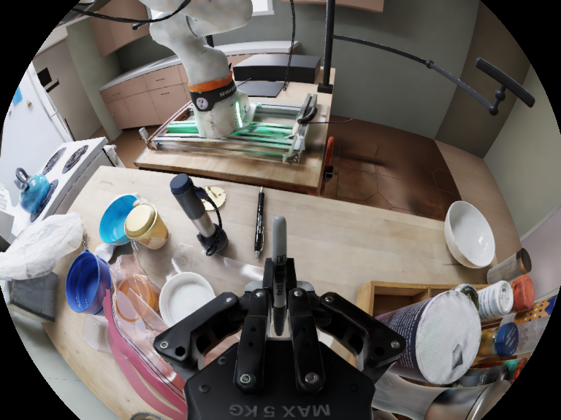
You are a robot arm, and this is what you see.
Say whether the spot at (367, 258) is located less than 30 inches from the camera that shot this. Yes.
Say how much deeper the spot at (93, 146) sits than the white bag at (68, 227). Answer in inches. Around 12.1 inches.
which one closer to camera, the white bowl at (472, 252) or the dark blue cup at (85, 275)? The dark blue cup.
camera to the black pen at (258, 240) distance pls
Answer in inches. Around 12.3 inches.
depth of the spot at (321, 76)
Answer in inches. Around 37.6 inches.
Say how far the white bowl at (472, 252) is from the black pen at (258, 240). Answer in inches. Around 17.1 inches.
